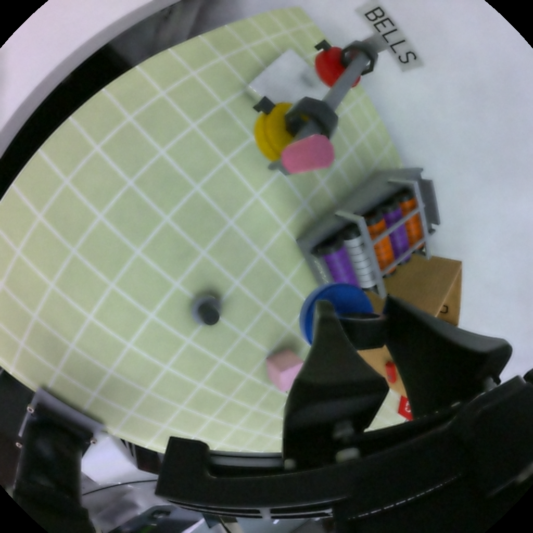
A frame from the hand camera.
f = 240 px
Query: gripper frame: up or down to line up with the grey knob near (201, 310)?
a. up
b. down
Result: b. down
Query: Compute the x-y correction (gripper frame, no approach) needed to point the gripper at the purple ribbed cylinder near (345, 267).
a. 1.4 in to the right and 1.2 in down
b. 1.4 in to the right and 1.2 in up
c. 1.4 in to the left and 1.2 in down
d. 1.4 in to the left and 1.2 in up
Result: a. 1.4 in to the right and 1.2 in down
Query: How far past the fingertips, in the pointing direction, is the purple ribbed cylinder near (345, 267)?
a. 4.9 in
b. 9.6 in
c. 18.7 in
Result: a. 4.9 in
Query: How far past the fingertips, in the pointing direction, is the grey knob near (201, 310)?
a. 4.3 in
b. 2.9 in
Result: b. 2.9 in
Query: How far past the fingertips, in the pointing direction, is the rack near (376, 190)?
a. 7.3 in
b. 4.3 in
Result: a. 7.3 in
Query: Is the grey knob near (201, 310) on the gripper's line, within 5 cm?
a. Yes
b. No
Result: b. No
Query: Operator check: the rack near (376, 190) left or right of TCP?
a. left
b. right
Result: b. right
